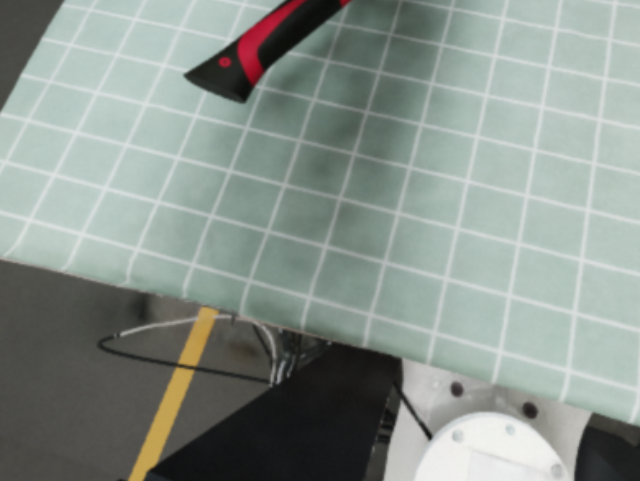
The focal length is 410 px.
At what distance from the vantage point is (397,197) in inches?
12.53

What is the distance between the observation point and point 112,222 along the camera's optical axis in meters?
0.372

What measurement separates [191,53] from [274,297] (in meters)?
0.228

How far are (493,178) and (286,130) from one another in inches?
6.85

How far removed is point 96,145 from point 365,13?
0.835 feet

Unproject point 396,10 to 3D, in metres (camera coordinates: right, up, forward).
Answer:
(0.069, 0.207, 0.335)

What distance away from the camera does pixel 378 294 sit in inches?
12.38

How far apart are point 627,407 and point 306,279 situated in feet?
0.782

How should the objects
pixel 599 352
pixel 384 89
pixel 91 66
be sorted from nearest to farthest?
pixel 599 352, pixel 384 89, pixel 91 66

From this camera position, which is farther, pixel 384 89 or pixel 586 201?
pixel 384 89

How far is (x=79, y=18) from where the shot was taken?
409mm

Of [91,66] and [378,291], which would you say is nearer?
[378,291]

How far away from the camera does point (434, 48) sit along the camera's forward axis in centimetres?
32.3

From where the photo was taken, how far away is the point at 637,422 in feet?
0.883

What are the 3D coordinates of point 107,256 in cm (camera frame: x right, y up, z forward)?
(-15.4, -0.6, 36.9)

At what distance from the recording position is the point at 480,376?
29.6cm

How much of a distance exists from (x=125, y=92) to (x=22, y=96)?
9.2 cm

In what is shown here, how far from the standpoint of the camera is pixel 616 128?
0.280 m

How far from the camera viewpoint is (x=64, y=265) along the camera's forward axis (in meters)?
0.375

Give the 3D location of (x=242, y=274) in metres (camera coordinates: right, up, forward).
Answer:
(-0.052, -0.021, 0.341)

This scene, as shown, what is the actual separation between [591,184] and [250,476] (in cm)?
34.1

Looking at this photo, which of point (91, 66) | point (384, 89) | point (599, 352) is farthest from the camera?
point (91, 66)
